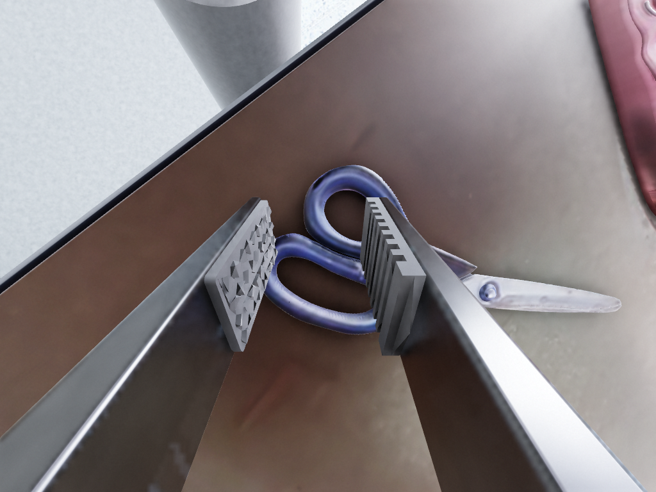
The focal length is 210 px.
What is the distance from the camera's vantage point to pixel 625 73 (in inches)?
4.66

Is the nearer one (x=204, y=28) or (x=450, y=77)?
(x=450, y=77)

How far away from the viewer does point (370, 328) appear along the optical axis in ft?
0.34

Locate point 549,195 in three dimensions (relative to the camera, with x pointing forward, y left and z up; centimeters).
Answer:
(12.6, -13.3, 3.0)

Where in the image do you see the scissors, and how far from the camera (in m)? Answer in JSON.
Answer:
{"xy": [336, 183], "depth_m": 0.098}

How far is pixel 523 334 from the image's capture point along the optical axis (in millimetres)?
128

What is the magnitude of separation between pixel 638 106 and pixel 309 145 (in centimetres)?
18.8

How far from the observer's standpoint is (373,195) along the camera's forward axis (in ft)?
0.33

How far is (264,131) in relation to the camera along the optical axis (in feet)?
0.34

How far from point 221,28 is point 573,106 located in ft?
1.04

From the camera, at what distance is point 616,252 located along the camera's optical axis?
0.14 metres

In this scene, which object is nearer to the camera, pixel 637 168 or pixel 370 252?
pixel 370 252

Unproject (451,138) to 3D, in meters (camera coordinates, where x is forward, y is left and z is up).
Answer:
(0.116, -0.068, 0.059)

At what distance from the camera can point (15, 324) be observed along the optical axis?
92 millimetres

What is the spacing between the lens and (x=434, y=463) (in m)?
0.03

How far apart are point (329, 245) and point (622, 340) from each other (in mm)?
208

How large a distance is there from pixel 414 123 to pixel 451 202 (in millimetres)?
47
